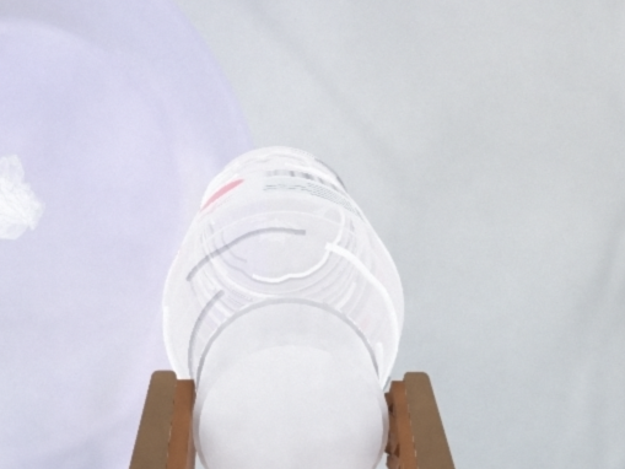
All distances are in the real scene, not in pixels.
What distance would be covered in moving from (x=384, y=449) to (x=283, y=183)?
0.261ft

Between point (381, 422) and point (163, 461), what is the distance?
3.6 centimetres

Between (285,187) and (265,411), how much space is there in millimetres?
73

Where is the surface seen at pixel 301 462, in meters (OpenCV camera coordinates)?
(-0.002, 0.038, 0.119)

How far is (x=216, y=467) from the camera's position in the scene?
118 mm

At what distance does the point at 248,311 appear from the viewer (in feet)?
0.426

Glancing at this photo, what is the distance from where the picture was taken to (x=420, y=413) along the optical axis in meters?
0.117

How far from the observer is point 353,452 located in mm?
119

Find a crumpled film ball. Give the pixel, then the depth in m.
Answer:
(5, 186), 0.390 m

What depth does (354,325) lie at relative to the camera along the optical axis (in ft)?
0.434

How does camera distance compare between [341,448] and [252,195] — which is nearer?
[341,448]

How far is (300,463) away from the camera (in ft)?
0.390

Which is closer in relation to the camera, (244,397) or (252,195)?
(244,397)

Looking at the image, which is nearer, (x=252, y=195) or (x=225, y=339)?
(x=225, y=339)

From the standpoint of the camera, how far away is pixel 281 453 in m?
0.118

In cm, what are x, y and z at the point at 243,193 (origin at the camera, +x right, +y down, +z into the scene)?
(-1.7, -1.0, 17.6)

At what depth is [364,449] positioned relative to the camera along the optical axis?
0.390 feet
